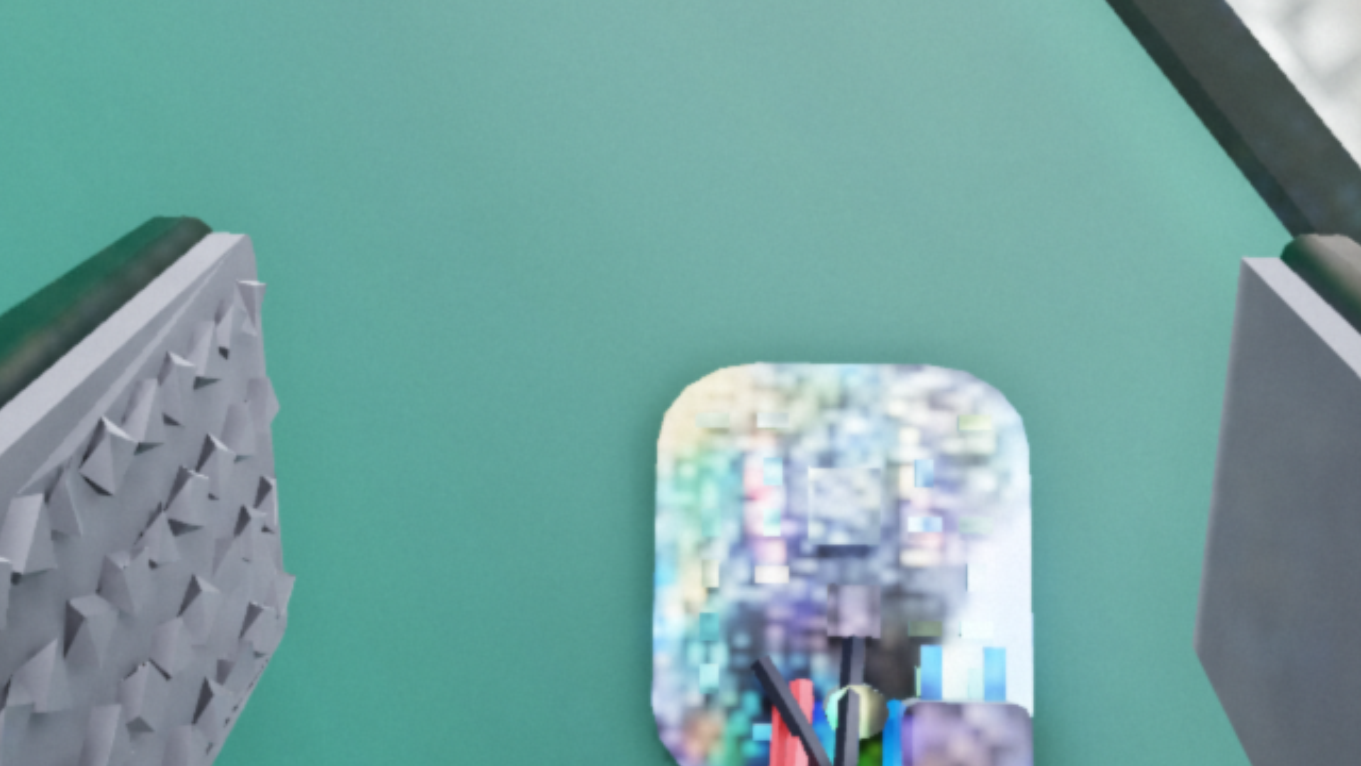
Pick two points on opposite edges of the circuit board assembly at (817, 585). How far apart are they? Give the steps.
Actual size ≈ 3.7 cm
Edge pixels: (654, 585), (1031, 585)
Size in the image = 1031 - 654 = 377 px
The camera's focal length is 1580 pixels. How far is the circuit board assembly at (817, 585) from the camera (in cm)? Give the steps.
Distance from the camera = focal length × actual size / size in the image = 1580 × 3.7 / 377 = 15.5 cm
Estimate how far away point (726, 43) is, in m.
0.167
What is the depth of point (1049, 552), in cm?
15.8
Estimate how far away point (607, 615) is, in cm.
15.8
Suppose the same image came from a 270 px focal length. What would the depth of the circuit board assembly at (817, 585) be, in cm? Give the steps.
Distance from the camera = focal length × actual size / size in the image = 270 × 3.7 / 377 = 2.6 cm
